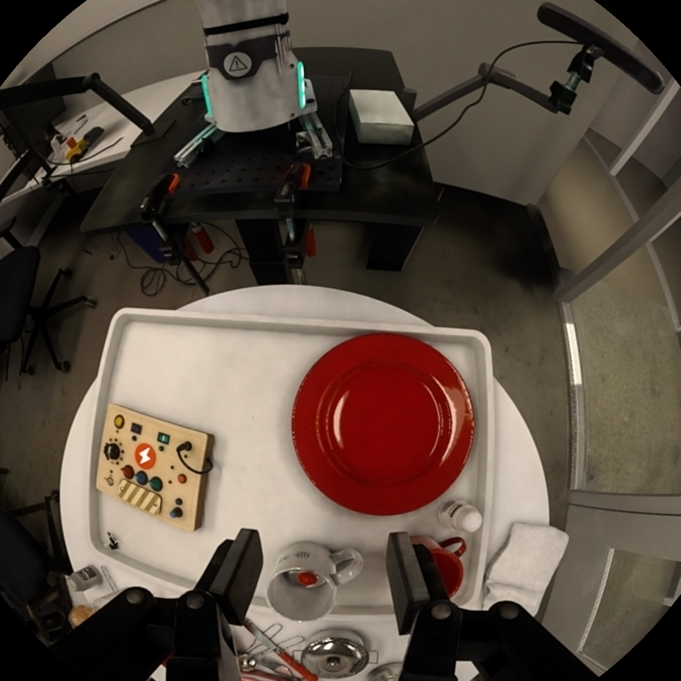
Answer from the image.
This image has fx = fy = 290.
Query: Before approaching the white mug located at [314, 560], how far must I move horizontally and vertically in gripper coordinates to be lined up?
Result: left: 0.9 inches / down: 7.4 inches
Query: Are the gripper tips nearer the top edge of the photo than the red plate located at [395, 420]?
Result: no
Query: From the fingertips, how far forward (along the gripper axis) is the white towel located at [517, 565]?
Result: 7.4 inches
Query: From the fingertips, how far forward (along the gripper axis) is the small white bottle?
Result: 7.5 inches
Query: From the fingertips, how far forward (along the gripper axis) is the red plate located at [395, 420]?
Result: 11.7 inches
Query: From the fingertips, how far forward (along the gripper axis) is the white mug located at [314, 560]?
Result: 6.7 inches
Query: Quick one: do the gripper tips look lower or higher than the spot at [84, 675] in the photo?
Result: higher
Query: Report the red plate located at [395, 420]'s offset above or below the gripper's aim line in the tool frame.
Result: down: 1.8 inches
